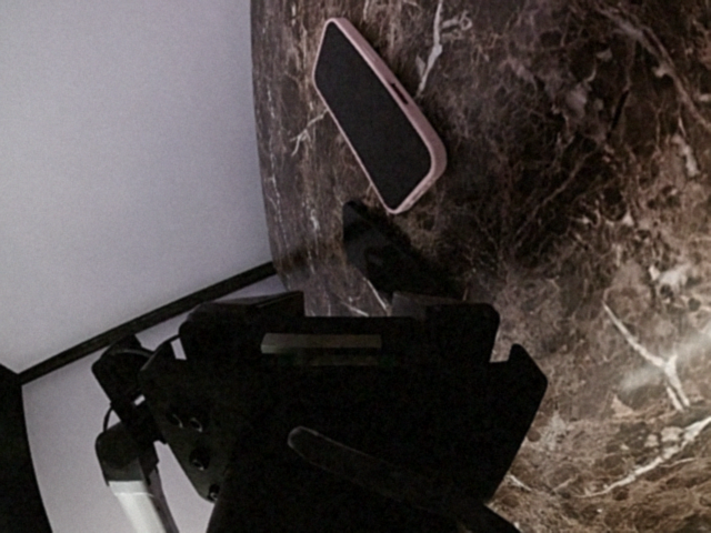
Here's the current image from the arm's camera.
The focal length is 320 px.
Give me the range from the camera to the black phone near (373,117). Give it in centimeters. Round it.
20 centimeters
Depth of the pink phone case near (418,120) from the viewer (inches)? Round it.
7 inches
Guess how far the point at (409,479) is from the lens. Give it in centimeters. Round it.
3 centimeters
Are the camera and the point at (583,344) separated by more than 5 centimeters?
yes
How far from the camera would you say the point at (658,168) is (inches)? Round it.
3 inches
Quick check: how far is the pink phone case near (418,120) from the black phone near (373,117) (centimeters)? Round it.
4 centimeters
